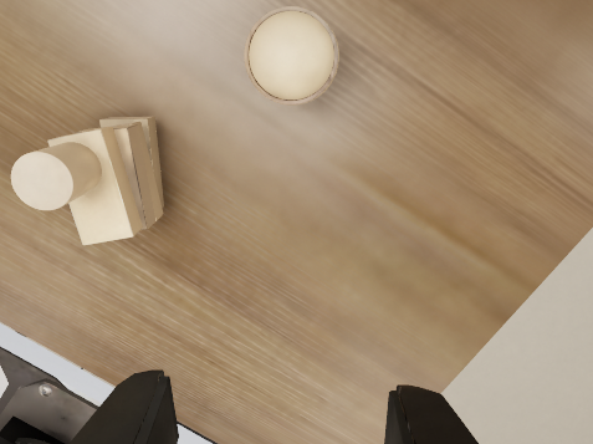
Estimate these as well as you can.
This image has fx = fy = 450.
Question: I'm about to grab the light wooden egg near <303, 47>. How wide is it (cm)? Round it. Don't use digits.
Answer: Four centimetres.

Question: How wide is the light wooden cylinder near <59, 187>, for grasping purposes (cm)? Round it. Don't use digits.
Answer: Three centimetres.

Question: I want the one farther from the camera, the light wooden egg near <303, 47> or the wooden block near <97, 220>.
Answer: The wooden block.

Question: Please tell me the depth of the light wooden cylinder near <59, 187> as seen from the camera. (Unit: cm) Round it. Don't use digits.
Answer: Twenty-one centimetres.

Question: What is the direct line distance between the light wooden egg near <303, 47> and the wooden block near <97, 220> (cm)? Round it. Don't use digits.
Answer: Fourteen centimetres.

